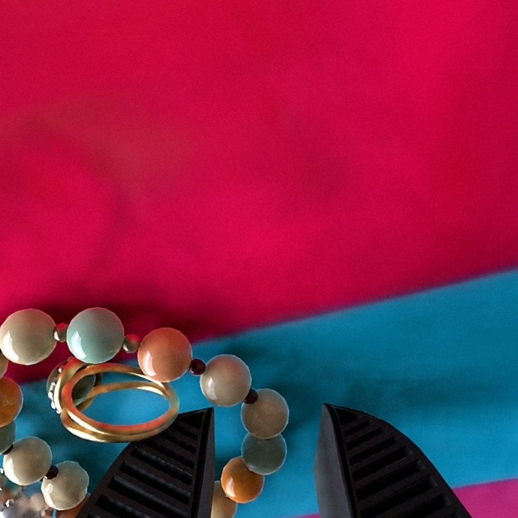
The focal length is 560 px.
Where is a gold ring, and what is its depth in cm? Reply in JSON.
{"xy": [76, 387], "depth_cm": 10.2}
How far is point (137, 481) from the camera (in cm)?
9.1
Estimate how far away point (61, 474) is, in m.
0.121
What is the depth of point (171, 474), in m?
0.095
